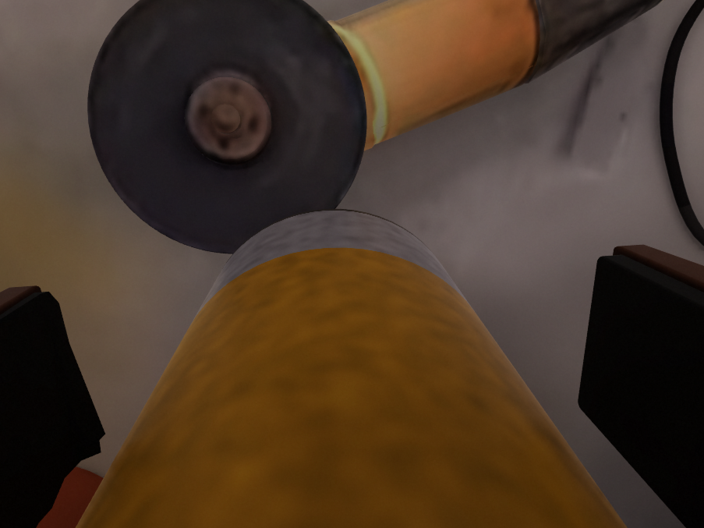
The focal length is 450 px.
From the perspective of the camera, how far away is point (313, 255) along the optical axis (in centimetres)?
9.7

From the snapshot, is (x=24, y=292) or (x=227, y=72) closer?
(x=24, y=292)

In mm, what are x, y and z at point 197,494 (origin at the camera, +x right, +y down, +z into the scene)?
(-15, 22, 42)

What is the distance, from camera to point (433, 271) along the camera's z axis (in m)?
0.11

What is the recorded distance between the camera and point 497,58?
20.5 centimetres

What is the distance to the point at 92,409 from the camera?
0.07 metres

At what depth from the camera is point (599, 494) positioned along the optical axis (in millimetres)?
56

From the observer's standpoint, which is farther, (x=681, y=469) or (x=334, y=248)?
(x=334, y=248)

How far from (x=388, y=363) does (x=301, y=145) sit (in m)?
0.13

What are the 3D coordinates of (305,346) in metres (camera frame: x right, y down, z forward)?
(-0.007, 0.012, 0.062)

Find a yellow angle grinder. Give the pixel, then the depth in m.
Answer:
[195, 139], 0.162 m

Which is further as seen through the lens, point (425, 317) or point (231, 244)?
point (231, 244)

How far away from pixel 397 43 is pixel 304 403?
183 millimetres

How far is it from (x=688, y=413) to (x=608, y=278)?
19mm

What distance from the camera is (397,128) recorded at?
0.21 m

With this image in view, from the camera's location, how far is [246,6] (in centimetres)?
16.3

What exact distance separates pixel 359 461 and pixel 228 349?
0.03 meters

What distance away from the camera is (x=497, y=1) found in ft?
0.65
